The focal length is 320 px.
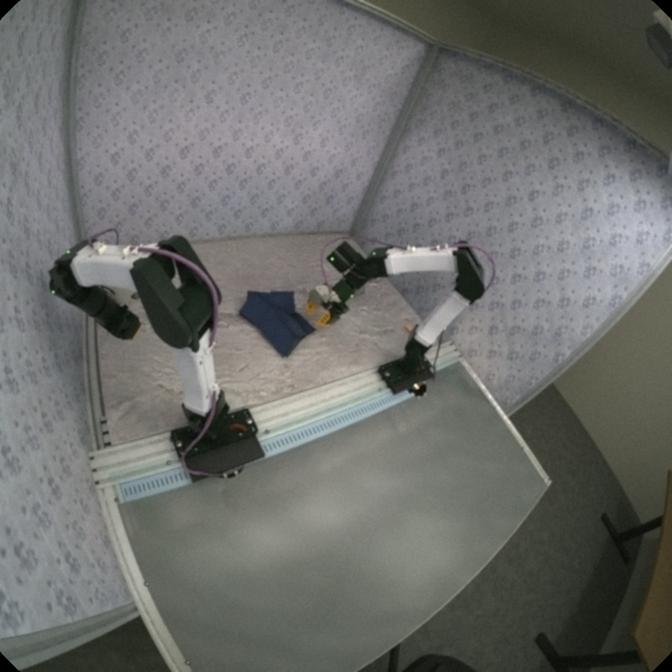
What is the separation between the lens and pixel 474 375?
1.12m

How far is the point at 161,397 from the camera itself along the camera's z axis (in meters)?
0.69

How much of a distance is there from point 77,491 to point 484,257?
50.23 inches

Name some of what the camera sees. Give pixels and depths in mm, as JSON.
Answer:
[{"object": "dark blue cloth", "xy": [266, 315], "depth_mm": 915}]

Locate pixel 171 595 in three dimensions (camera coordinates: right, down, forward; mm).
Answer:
(-322, 508, 415)

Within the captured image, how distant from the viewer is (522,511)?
0.77 metres

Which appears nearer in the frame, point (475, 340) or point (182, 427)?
point (182, 427)

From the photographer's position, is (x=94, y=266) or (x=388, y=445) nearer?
(x=94, y=266)

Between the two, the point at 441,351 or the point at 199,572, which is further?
the point at 441,351

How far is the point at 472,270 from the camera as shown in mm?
671

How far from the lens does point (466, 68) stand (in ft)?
2.60

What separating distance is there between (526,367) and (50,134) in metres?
1.52

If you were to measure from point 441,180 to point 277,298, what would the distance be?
2.460 feet

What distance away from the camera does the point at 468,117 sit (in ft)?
2.86

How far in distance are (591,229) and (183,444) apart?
3.907 feet

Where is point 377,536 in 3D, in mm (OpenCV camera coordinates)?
(97, 466, 634)

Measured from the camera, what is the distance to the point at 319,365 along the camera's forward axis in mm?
919

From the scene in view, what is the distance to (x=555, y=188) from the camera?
2.352 feet
